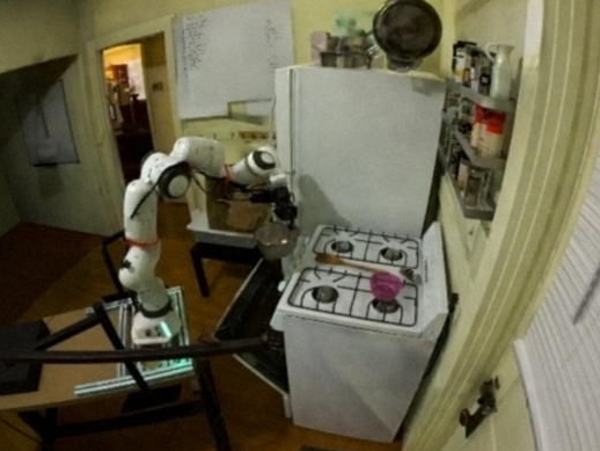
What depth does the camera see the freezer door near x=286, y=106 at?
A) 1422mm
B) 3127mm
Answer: A)
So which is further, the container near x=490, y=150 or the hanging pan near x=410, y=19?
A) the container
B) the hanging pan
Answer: B)
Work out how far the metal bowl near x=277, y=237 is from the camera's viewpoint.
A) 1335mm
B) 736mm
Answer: A)
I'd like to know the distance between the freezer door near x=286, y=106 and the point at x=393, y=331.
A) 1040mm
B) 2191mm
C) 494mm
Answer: A)
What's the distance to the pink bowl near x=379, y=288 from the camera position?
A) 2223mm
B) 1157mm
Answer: B)
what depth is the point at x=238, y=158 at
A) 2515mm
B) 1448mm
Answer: A)
